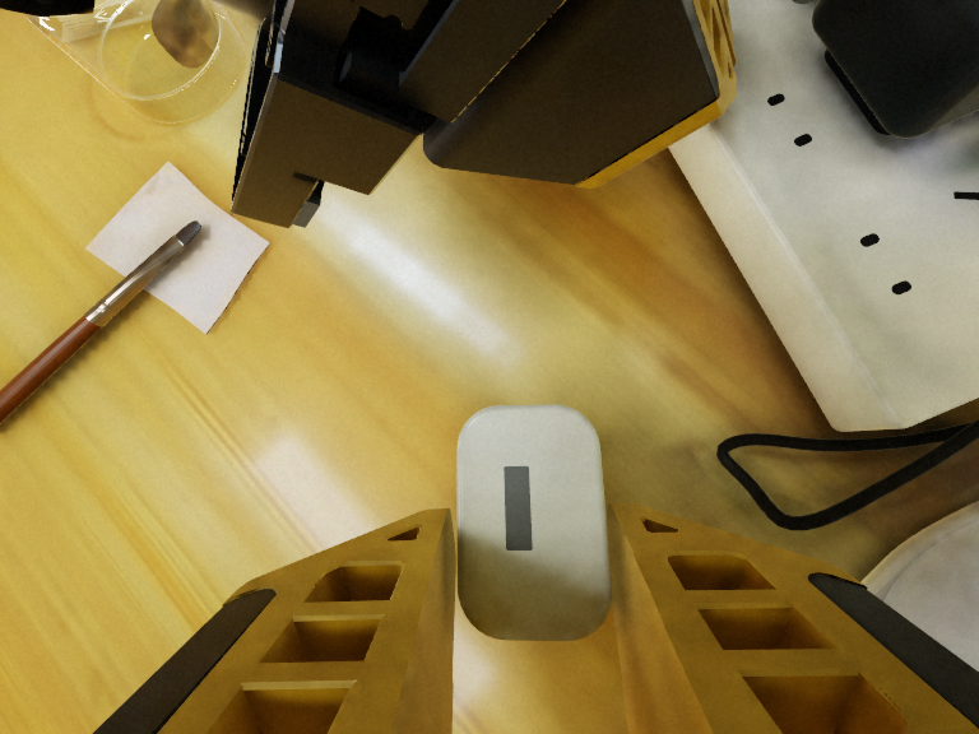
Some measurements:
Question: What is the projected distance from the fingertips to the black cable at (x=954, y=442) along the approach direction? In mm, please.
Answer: 26 mm

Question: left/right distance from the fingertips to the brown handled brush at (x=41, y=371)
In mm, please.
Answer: left 153 mm

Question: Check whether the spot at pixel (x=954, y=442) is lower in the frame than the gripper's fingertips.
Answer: no

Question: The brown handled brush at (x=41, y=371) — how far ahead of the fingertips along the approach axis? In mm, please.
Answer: 68 mm

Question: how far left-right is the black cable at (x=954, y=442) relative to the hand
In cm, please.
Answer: right 10 cm

